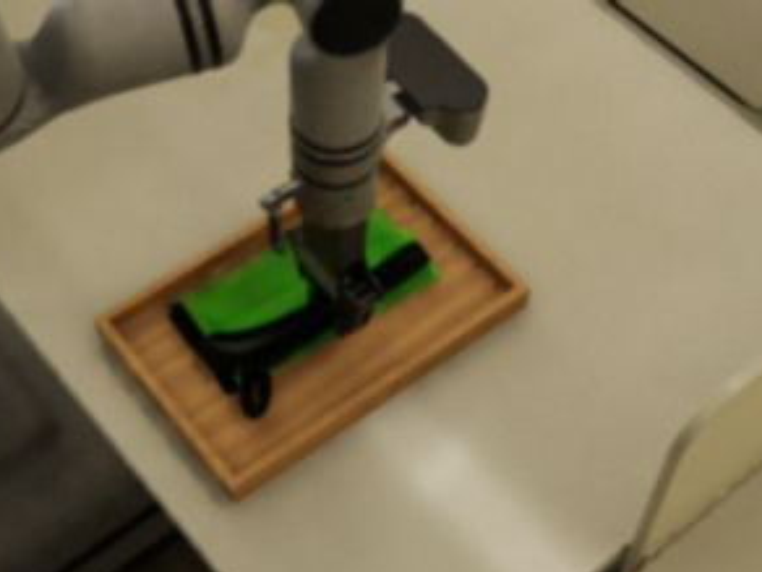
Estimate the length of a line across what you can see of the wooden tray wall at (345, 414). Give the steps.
Actual size ≈ 28.3 cm
Endpoints: (227, 495), (521, 296)
Apparent size = √((521 - 227)² + (495 - 296)²) = 355 px
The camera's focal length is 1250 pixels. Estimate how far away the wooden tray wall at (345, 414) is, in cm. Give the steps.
Depth = focal length · actual size / apparent size = 1250 · 28.3 / 355 = 99.6 cm
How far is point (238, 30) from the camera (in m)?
0.652
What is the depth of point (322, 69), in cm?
69.1
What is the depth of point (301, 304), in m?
0.988
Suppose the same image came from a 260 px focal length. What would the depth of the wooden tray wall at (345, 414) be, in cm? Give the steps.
Depth = focal length · actual size / apparent size = 260 · 28.3 / 355 = 20.7 cm
